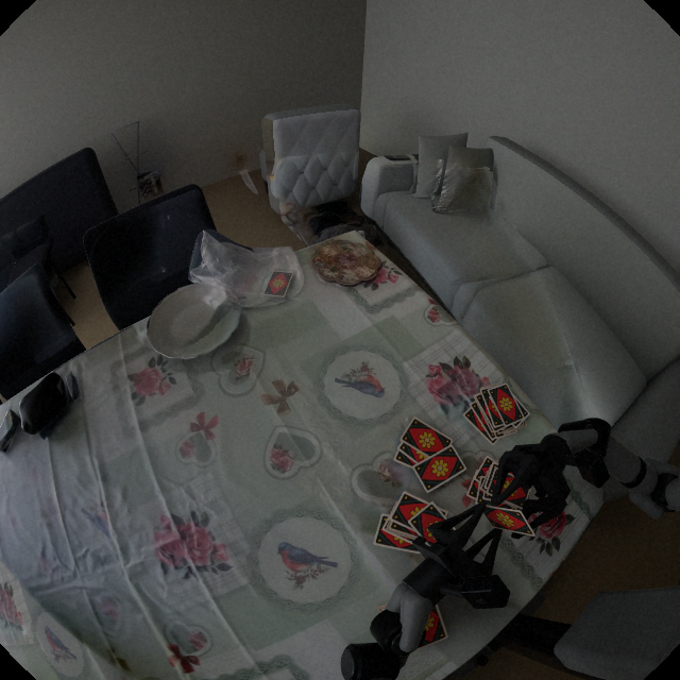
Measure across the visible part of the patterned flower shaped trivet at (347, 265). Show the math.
Actual size ~ 17.7 cm
Edge pixels: (312, 265), (382, 265)
Size in the image = 382 - 312 = 70 px
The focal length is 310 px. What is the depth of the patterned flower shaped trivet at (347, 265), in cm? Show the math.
Distance from the camera = focal length * actual size / size in the image = 310 * 17.7 / 70 = 78.4 cm
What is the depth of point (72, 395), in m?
0.52
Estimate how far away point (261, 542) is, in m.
0.41
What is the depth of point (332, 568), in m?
0.39
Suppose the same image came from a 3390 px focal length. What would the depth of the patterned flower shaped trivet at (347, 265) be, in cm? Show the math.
Distance from the camera = focal length * actual size / size in the image = 3390 * 17.7 / 70 = 857.2 cm
